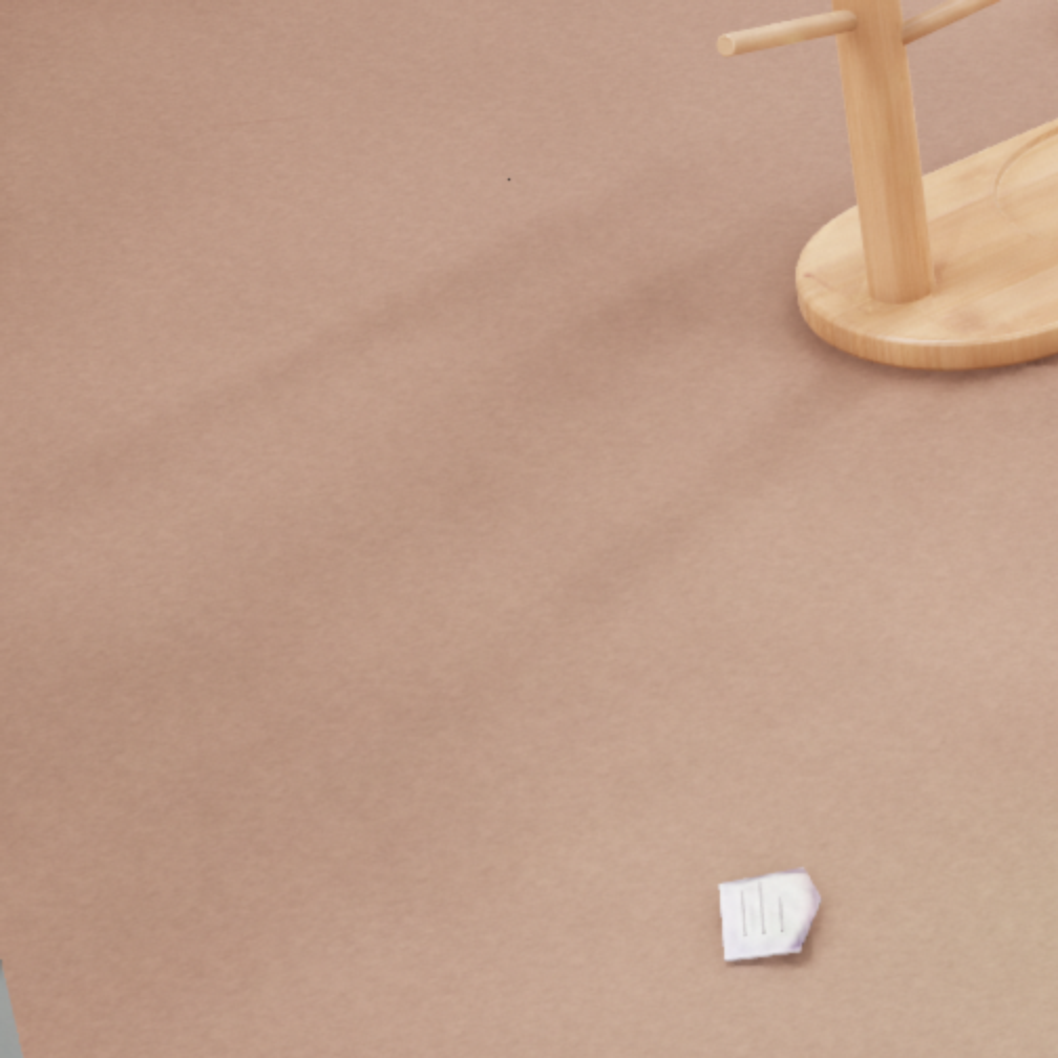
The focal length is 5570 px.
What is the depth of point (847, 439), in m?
1.978
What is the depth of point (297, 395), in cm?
204.4
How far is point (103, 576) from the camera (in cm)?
194.3
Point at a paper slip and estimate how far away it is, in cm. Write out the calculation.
Pixel: (765, 920)
Edges: (722, 920), (818, 907)
Apparent span = sqrt((818 - 722)^2 + (920 - 907)^2) = 97 px
True span: about 3.0 cm
Depth = focal length * true span / apparent span = 5570 * 3.0 / 97 = 172.3 cm
